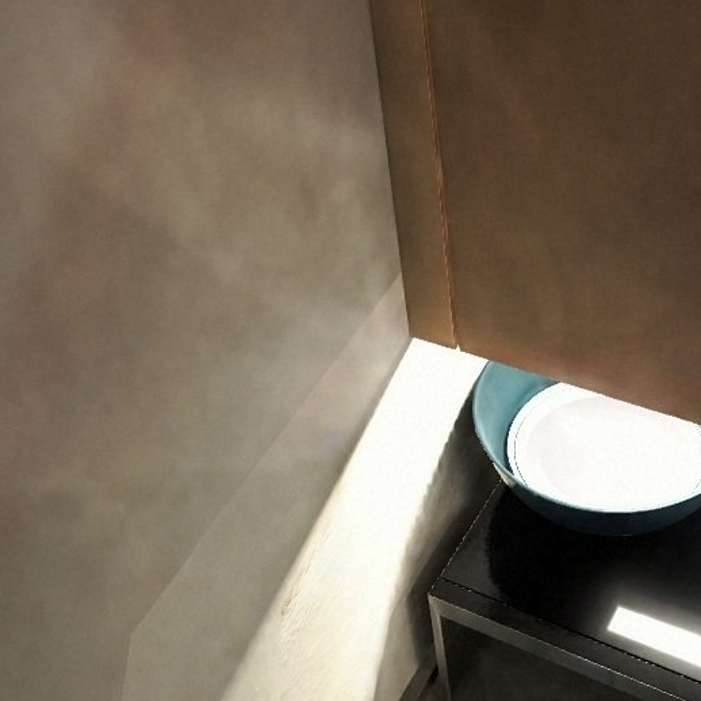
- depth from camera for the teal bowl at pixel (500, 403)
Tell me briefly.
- That's 157 centimeters.
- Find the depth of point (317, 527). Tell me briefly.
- That's 127 centimeters.
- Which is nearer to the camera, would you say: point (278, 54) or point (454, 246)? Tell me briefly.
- The nearer one is point (278, 54).
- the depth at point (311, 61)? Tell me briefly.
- 103 centimeters or so.
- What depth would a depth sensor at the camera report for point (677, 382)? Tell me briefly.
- Looks like 119 centimeters.
